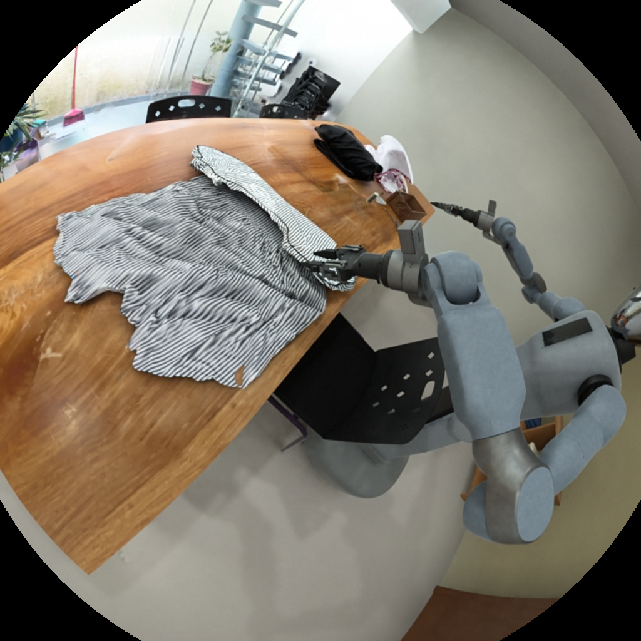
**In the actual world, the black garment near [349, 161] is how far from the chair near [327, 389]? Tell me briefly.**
Estimated: 95.8 centimeters.

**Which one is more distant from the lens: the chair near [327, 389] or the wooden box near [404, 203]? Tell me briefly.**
The wooden box lies farther out.

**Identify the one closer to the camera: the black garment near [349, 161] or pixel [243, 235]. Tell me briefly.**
The closer one is pixel [243, 235].

